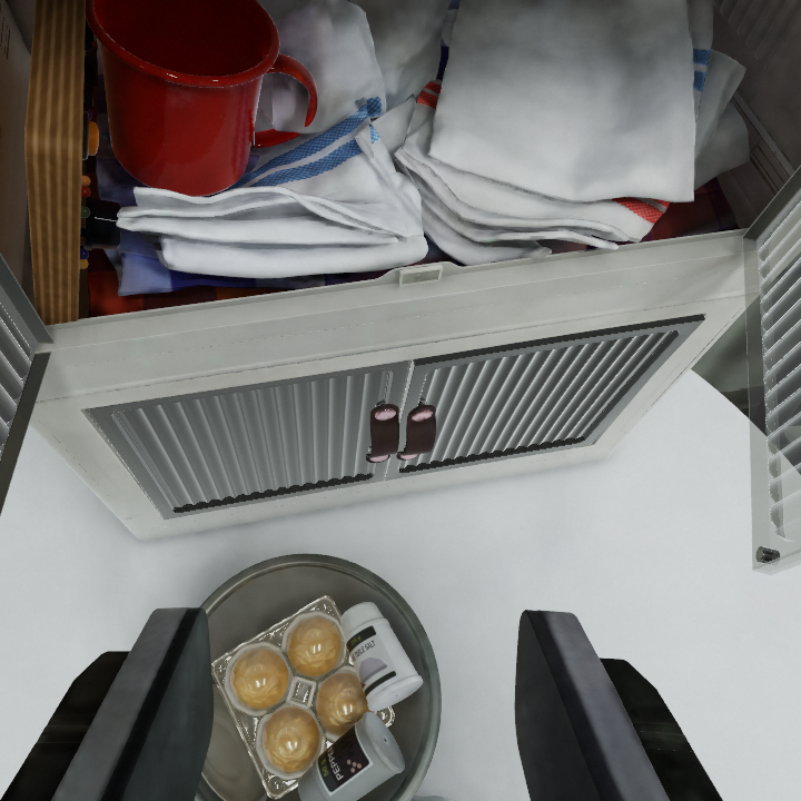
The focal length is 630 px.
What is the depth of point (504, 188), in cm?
34.7
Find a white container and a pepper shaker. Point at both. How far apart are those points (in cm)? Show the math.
White container: pixel (384, 666), depth ≈ 45.1 cm
Pepper shaker: pixel (339, 771), depth ≈ 42.8 cm
Offset across the image ≈ 6.9 cm
Depth offset = 45.1 - 42.8 = 2.3 cm
Total distance = √(offset across the image² + depth offset²) = √(6.9² + 2.3²) = 7.3 cm
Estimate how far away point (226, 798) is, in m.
0.423
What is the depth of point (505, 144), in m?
0.344
